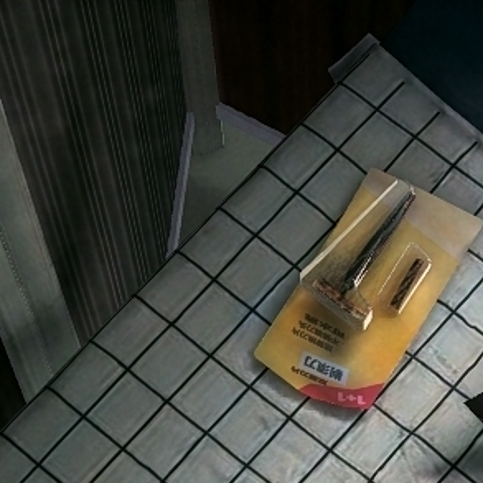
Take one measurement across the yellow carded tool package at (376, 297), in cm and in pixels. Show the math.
Actual size ≈ 9.3 cm
Edges: (315, 258), (421, 325)
Apparent size = √((421 − 315)² + (325 − 258)²) = 125 px
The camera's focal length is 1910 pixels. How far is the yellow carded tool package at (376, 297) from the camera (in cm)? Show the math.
Distance from the camera = focal length × actual size ÷ apparent size = 1910 × 9.3 ÷ 125 = 142.1 cm
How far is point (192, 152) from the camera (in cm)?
231.8
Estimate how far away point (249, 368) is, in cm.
140.4
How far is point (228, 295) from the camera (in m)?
1.43
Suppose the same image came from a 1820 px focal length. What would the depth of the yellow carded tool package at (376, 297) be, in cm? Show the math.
Distance from the camera = focal length × actual size ÷ apparent size = 1820 × 9.3 ÷ 125 = 135.4 cm
